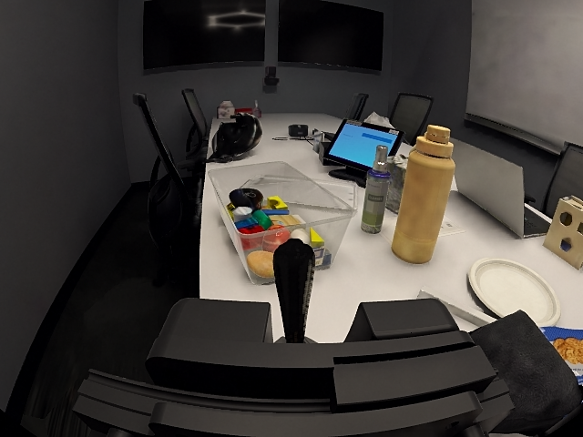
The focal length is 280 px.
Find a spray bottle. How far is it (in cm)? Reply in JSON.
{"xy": [379, 172], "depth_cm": 55.5}
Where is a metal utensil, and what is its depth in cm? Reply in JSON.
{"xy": [296, 297], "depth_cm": 13.4}
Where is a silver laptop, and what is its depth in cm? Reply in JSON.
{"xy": [480, 171], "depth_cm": 68.0}
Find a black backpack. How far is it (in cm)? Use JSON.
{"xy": [229, 139], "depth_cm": 111.0}
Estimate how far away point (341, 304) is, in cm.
41.8
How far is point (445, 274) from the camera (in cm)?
47.8
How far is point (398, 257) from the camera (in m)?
0.525
